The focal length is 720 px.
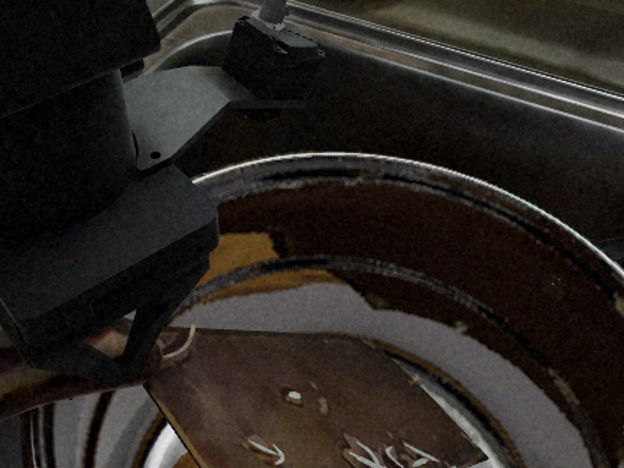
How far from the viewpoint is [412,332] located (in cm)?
48.7

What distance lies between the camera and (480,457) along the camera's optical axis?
422mm

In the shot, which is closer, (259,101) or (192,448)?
(259,101)

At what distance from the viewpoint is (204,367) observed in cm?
34.2

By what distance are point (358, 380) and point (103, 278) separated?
252 mm

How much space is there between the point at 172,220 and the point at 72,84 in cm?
5.3

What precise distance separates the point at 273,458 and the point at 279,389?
51 mm

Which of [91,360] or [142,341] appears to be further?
[142,341]

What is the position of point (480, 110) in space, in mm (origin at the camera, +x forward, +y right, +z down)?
(406, 92, -68)

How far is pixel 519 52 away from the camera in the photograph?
0.42 meters

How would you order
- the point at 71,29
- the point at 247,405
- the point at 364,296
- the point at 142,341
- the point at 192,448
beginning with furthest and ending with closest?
the point at 364,296 > the point at 247,405 > the point at 192,448 > the point at 142,341 > the point at 71,29

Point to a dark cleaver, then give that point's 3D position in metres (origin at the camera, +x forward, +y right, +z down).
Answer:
(269, 405), at (0.347, -0.021, 0.083)

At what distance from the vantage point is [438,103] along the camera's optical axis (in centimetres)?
41.3

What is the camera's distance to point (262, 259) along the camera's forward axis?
0.45 m

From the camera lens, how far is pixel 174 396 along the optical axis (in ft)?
1.02

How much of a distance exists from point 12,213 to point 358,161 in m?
0.25

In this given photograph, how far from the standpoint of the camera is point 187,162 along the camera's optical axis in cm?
45.9

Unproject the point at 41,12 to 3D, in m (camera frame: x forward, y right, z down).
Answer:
(0.149, -0.057, -0.046)
